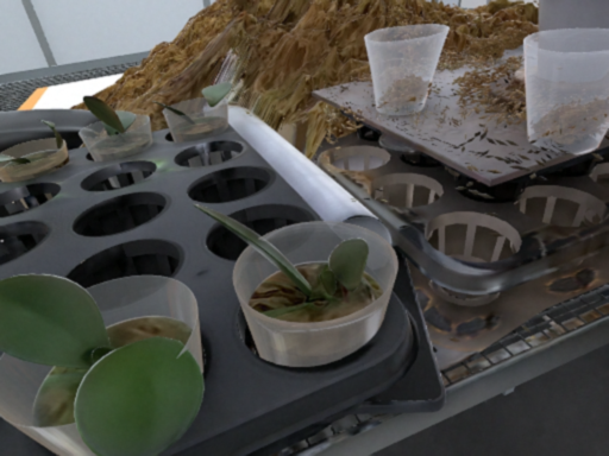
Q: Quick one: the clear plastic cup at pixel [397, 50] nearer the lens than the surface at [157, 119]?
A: yep
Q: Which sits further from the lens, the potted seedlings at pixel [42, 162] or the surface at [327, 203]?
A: the potted seedlings at pixel [42, 162]
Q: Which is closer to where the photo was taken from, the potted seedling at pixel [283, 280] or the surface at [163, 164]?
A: the potted seedling at pixel [283, 280]
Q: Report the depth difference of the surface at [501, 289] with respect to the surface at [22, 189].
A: approx. -4.9 in
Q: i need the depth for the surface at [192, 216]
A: approx. 12.0 in
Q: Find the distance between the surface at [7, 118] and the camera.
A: approx. 29.9 in
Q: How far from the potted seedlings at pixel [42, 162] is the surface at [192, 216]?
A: approx. 8.9 in
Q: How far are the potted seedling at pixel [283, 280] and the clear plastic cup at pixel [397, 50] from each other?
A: approx. 9.9 in
